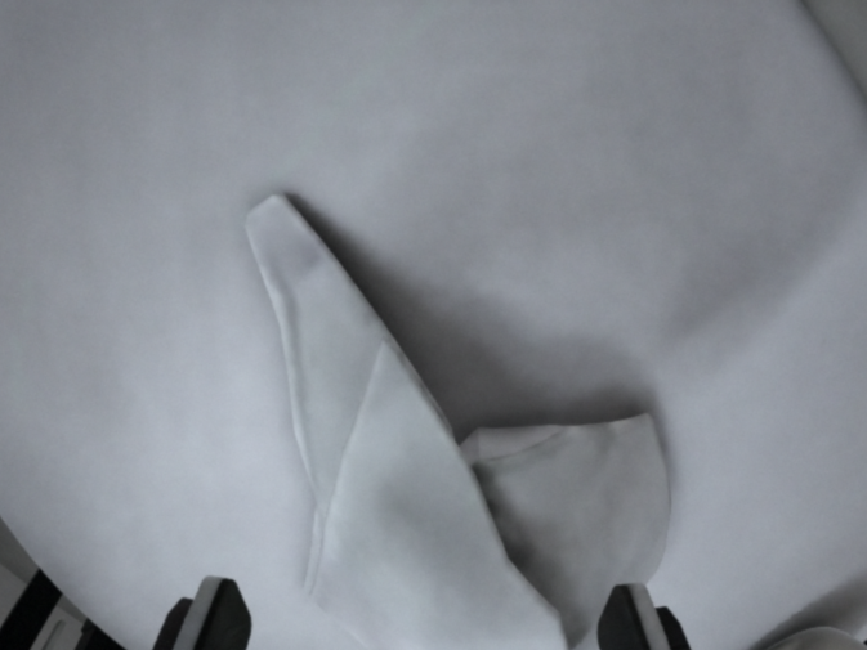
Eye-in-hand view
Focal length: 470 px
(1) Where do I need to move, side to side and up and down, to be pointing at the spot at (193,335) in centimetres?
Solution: left by 8.3 cm; up by 3.3 cm
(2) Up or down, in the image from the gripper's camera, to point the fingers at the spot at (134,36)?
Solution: up
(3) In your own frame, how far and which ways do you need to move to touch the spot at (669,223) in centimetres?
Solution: right by 8.0 cm; up by 7.5 cm; forward by 6.6 cm
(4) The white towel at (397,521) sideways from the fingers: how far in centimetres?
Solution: left by 0.7 cm
